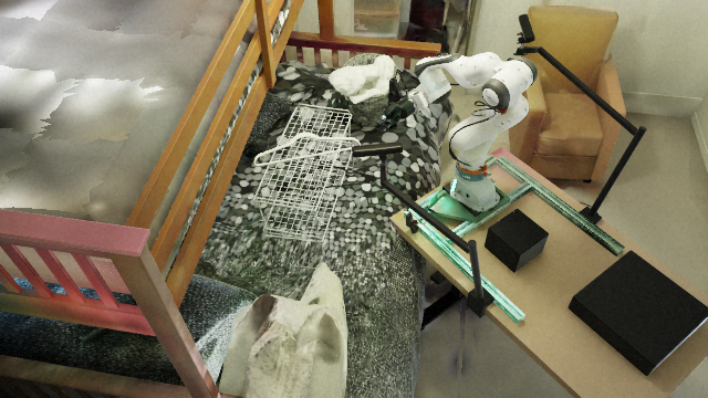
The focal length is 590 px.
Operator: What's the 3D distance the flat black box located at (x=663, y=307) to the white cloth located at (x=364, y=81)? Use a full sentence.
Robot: A straight line from the flat black box located at (x=663, y=307) to the white cloth located at (x=364, y=81) would be 1.51 m long.
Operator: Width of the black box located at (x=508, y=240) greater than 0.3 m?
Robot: No.
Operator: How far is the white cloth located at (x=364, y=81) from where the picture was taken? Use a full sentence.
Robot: In this image, the depth of the white cloth located at (x=364, y=81) is roughly 2.66 m.
